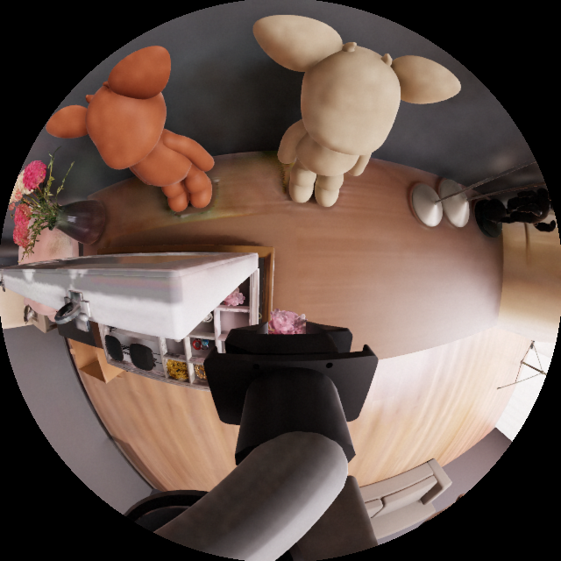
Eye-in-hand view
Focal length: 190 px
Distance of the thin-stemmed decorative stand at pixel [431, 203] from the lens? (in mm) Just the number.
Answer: 281
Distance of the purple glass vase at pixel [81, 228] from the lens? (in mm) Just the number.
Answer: 241
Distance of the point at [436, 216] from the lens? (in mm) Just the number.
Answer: 293
